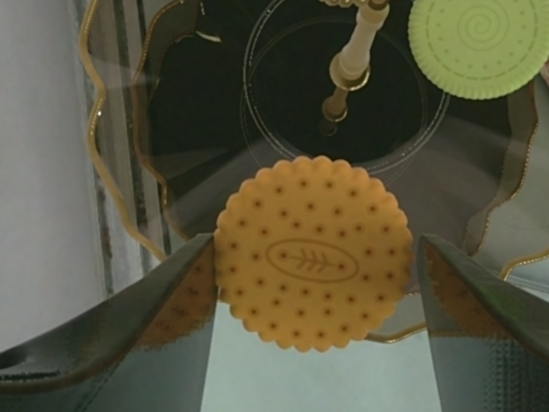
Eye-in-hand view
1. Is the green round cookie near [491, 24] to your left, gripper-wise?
No
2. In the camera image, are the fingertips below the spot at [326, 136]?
Yes
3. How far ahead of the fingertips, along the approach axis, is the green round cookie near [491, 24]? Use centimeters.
Approx. 7.9 centimetres
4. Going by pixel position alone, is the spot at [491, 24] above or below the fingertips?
Above
